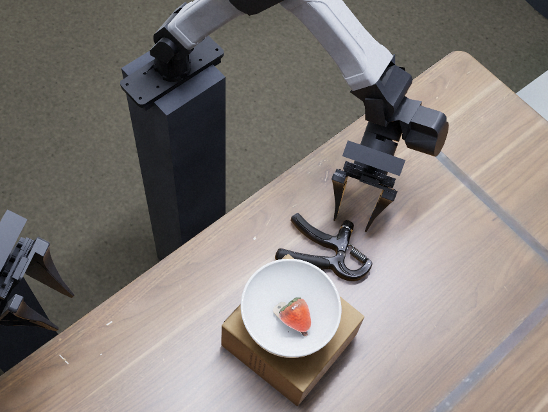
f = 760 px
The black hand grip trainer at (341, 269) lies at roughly 1.24 m from the camera.
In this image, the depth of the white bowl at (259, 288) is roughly 1.10 m.
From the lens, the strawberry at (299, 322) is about 1.06 m away.
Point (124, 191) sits 2.29 m from the camera.
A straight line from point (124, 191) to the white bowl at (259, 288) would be 1.28 m long.
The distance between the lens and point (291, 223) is 1.29 m.
